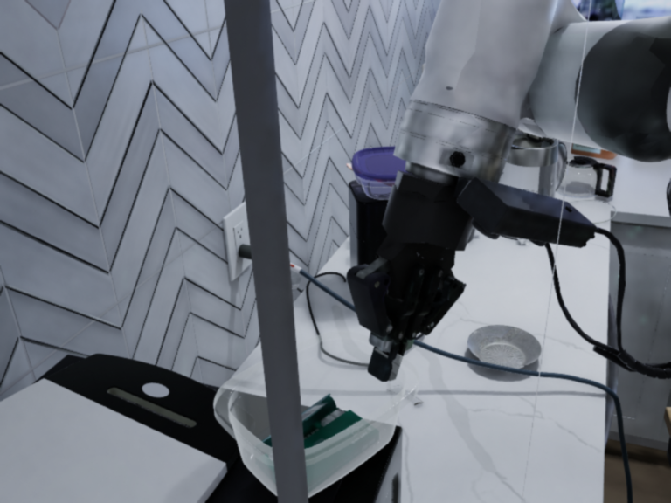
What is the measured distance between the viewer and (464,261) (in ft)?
5.010

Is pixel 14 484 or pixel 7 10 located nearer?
pixel 14 484

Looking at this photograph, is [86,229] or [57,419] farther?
[86,229]

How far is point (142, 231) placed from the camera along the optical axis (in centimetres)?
86.8

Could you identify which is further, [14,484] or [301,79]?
[301,79]

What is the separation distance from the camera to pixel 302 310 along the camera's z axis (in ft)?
4.455

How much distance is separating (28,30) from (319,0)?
0.764 m

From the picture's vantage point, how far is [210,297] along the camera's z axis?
105.8 cm

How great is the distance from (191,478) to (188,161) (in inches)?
21.93

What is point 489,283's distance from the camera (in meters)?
1.431

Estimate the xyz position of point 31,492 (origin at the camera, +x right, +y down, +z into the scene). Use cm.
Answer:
(-23.2, 18.4, 48.7)

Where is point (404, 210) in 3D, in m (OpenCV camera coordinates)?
(0.054, -0.032, 0.498)

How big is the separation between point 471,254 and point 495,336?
0.364 m

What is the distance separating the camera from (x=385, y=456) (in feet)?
1.759

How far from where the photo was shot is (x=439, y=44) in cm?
47.4

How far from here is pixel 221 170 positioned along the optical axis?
3.400ft

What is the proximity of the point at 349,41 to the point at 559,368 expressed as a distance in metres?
0.864
